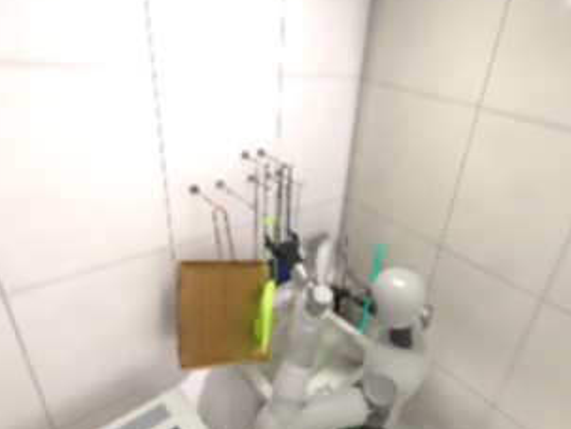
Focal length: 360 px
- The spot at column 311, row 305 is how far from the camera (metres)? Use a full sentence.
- The spot at column 311, row 305 appears at a camera distance of 0.99m.
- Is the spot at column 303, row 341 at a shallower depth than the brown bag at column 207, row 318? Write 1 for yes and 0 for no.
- 1
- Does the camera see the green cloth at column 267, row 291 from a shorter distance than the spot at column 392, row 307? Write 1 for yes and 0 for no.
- 0
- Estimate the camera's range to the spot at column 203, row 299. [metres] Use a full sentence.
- The spot at column 203, row 299 lies at roughly 1.34m from the camera.
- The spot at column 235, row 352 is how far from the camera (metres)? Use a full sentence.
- Relative to the camera, the spot at column 235, row 352 sits at a depth of 1.42m.
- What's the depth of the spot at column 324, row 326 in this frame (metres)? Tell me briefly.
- The depth of the spot at column 324, row 326 is 1.93m.
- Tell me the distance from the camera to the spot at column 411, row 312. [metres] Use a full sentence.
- From where the picture was taken, the spot at column 411, row 312 is about 1.05m away.
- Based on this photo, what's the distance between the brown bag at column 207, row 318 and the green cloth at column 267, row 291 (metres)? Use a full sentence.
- Going straight from the brown bag at column 207, row 318 to the green cloth at column 267, row 291 covers 0.22m.
